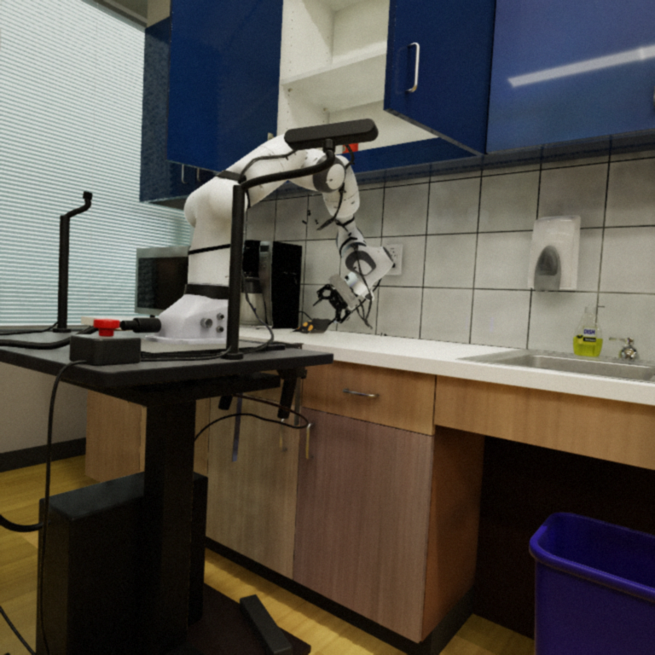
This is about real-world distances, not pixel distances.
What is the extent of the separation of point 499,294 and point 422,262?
32.7 cm

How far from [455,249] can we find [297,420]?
3.004ft

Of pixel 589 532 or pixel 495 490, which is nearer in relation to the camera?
pixel 589 532

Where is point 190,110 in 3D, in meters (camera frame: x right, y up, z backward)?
(-0.463, 0.734, -1.687)

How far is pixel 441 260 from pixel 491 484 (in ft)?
2.68

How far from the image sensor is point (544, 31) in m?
1.31

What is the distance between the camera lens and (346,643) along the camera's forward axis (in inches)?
56.50

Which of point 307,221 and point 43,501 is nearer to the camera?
point 43,501

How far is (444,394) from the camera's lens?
4.079 feet

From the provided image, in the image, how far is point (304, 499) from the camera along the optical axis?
152.6 centimetres

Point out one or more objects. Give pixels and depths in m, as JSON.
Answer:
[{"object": "dispenser lever", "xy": [551, 265], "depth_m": 1.543}, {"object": "low door", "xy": [380, 569], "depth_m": 1.361}, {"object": "cabinet door", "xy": [443, 62], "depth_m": 1.248}]

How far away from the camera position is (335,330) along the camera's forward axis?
2.19 m

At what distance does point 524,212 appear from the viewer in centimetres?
170.1

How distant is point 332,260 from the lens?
2200 millimetres

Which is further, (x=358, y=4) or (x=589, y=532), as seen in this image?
(x=358, y=4)

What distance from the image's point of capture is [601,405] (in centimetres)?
103.2

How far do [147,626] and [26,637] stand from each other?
0.53 meters

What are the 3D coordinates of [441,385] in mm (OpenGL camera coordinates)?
(285, -146, -1249)
